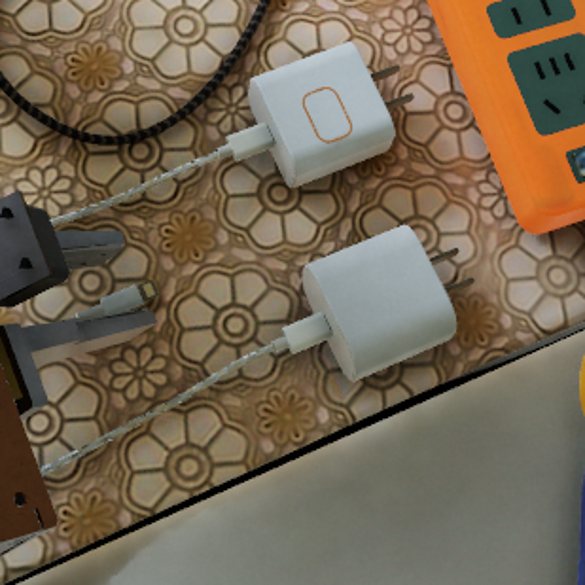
Estimate depth: the white charger at pixel (x=368, y=301). In centimetres, please. 48.4 cm
the depth at the spot at (x=184, y=337)? In centimetres, please. 50.6 cm
What's the z-distance of the spot at (x=84, y=468) from the camera? In centimetres, please. 48.7 cm
What's the 3D distance the white charger at pixel (x=368, y=301) to the spot at (x=275, y=110)? In centimetres, please. 8.0 cm
